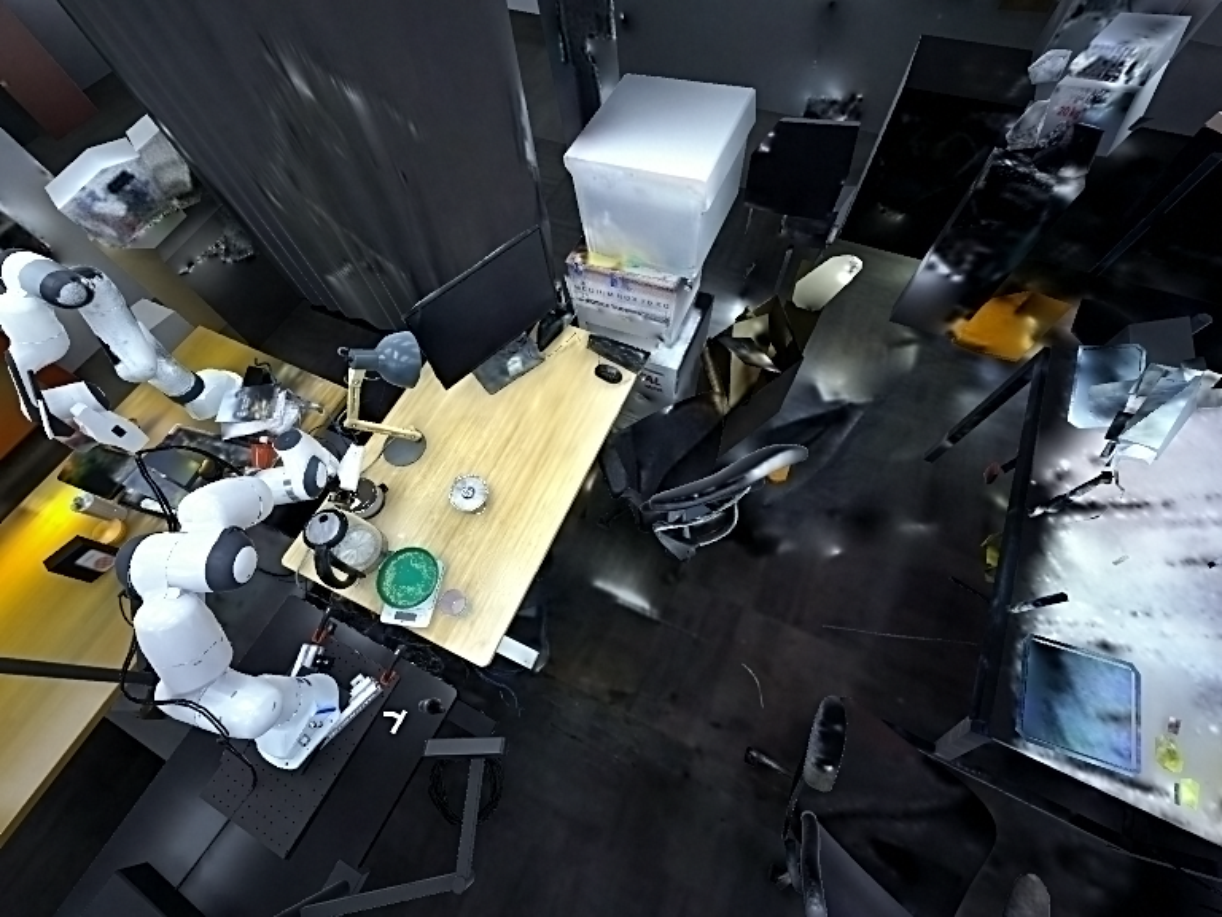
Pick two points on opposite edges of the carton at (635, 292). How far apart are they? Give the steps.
Actual size ≈ 49.8 cm
Opposite edges: (569, 274), (688, 307)
Apparent size = √((688 - 569)² + (307 - 274)²) = 123 px
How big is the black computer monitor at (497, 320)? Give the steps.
Actual size ≈ 50.2 cm
Opposite edges: (429, 365), (552, 284)
Apparent size = √((552 - 429)² + (365 - 284)²) = 147 px
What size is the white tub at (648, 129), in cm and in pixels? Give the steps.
Actual size ≈ 58.8 cm
Opposite edges: (579, 134), (736, 195)
Apparent size = √((736 - 579)² + (195 - 134)²) = 168 px
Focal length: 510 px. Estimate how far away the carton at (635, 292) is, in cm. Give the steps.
Depth = focal length × actual size / apparent size = 510 × 49.8 / 123 = 206.5 cm
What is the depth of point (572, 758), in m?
2.01
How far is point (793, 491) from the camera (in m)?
2.47
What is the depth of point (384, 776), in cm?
132.0
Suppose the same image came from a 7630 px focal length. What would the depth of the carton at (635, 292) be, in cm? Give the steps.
Depth = focal length × actual size / apparent size = 7630 × 49.8 / 123 = 3089.2 cm
